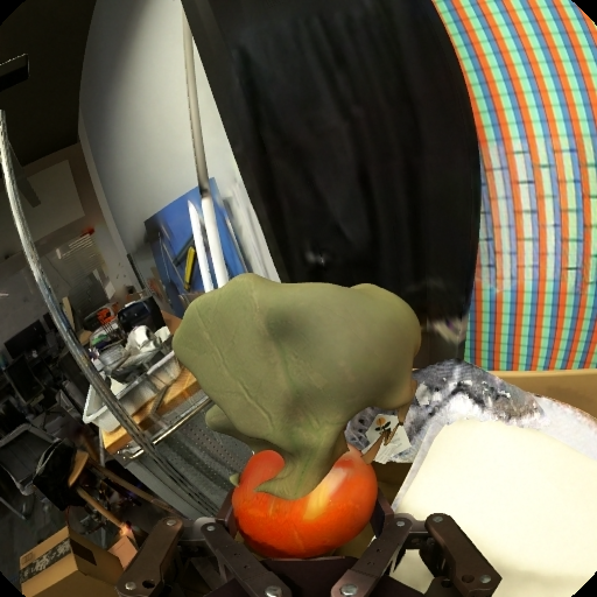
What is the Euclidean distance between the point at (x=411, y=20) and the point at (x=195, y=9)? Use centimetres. Around 52.7cm.
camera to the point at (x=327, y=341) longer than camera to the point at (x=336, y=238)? no
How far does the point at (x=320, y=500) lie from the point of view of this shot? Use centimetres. Looks like 10.9cm.
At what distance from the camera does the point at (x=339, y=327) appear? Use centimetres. Looks like 11.6cm.
